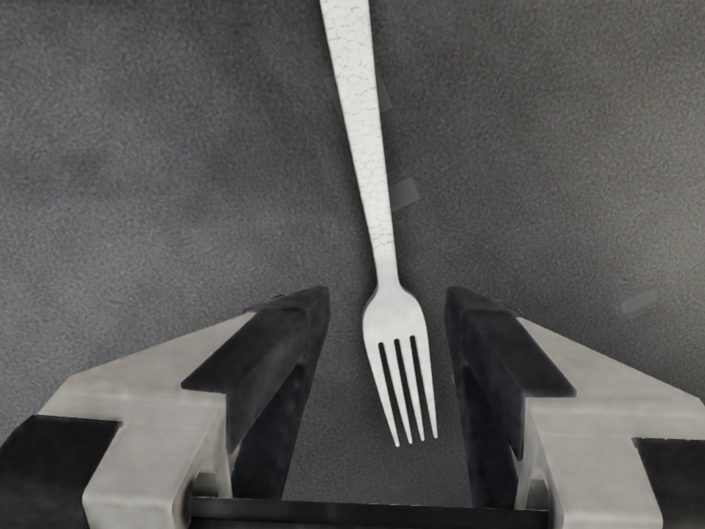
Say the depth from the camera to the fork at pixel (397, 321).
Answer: 26.8 cm
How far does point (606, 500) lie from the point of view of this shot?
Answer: 7.6 cm
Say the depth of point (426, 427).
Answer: 30.3 cm
